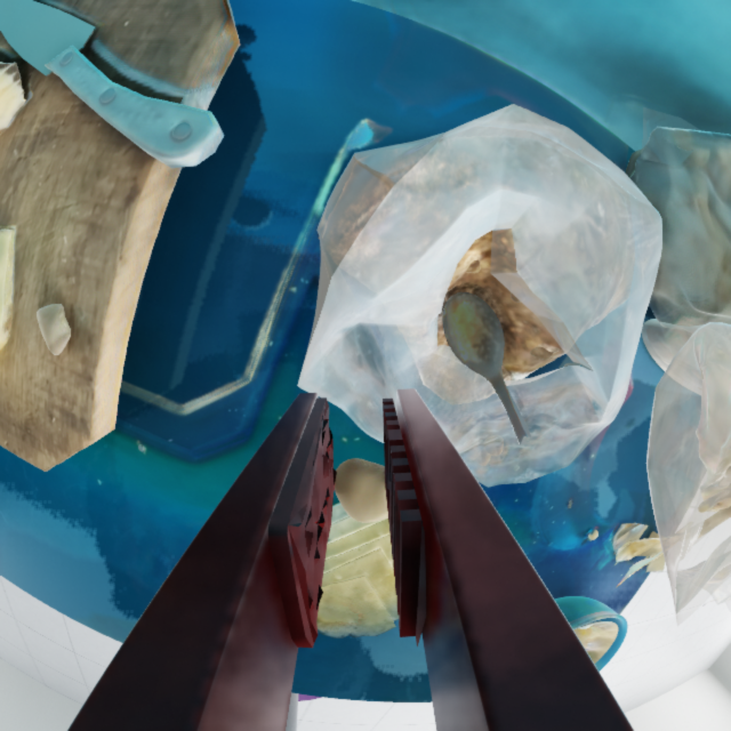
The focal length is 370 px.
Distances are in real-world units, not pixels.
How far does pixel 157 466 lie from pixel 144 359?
59 millimetres

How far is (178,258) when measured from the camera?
0.158m

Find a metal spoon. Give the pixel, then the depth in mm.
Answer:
[473,320], 172 mm

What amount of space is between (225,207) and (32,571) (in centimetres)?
31.1

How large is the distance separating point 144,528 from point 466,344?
0.687ft

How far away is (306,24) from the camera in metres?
0.140

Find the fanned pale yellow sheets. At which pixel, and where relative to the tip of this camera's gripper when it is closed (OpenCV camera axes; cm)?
(344, 618), offset (-1.3, 15.0, 12.9)

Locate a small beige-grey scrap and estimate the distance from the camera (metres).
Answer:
[50,318], 0.098 metres

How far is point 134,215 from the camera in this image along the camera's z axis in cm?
10.2

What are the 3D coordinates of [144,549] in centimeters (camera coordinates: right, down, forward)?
(-13.7, 11.5, 18.5)

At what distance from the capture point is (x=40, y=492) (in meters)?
0.170

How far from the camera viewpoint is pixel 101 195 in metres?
0.099

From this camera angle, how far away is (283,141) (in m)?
0.153

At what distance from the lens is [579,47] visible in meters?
0.153

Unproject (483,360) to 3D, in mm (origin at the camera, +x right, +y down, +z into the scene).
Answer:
(56, -2, 170)

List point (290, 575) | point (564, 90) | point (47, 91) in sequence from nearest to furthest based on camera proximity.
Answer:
point (290, 575), point (47, 91), point (564, 90)

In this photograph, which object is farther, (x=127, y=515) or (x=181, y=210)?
(x=127, y=515)

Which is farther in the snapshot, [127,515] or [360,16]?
[127,515]

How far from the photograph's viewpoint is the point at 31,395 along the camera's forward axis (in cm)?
11.0

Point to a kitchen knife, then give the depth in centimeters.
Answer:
(170, 138), 8.8 centimeters

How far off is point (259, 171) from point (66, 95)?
0.099 meters
